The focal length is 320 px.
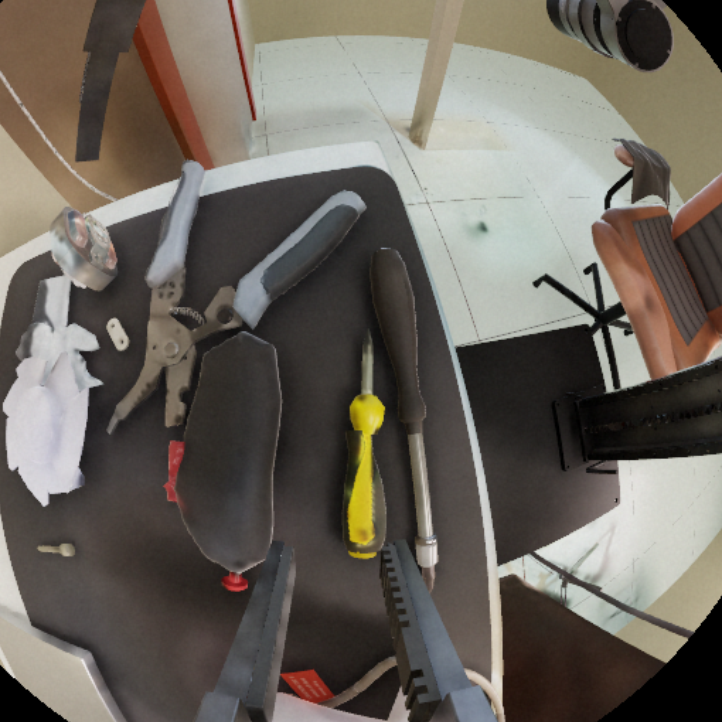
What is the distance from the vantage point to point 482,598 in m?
0.145

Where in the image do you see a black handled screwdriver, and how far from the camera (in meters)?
(390, 272), 0.160 meters

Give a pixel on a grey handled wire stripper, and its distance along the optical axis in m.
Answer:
(255,296), 0.160 m

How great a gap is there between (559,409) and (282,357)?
27.52 inches

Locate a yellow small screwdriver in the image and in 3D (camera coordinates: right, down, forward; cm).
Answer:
(360, 542), at (0.1, 8.3, 13.2)

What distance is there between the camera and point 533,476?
2.033ft

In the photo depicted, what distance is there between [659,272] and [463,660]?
3.482 feet

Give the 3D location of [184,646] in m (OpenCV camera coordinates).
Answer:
(-0.099, 0.178, 0.121)

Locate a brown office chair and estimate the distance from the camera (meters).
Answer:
[664,282], 0.644 meters

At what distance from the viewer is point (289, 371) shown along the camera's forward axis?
0.547 feet

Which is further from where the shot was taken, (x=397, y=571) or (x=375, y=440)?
(x=375, y=440)

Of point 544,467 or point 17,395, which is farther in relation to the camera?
point 544,467

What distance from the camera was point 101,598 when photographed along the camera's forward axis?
0.394 feet

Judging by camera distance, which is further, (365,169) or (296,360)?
(365,169)

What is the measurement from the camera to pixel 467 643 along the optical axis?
0.450ft

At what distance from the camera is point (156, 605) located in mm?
126

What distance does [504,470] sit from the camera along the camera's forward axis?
61.9cm

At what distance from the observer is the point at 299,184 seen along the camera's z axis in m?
0.196

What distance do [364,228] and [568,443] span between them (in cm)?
70.3

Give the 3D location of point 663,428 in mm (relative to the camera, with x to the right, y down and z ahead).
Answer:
(551, 136, 400)

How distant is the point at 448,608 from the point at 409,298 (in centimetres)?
17.5
